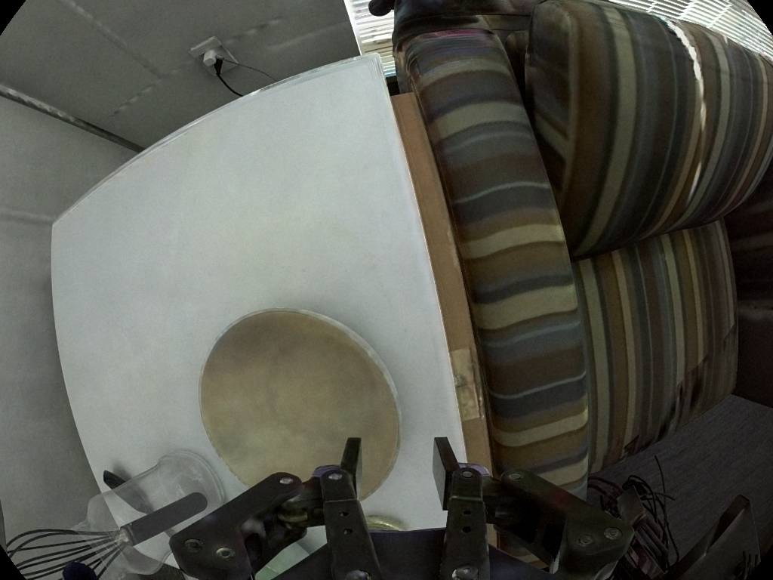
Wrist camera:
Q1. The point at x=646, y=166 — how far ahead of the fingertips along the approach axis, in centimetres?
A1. 10.9 cm

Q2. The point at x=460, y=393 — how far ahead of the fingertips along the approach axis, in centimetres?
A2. 12.9 cm

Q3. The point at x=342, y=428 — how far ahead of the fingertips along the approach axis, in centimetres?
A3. 10.0 cm

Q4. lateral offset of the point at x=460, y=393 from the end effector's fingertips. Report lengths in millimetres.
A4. 63 mm to the right

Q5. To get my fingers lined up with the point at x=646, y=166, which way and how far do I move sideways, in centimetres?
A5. 29.9 cm to the right

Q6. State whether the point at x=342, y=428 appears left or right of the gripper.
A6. Left

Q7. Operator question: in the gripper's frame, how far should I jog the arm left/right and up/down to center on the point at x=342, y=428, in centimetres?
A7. 4.4 cm to the left, then 3.0 cm down

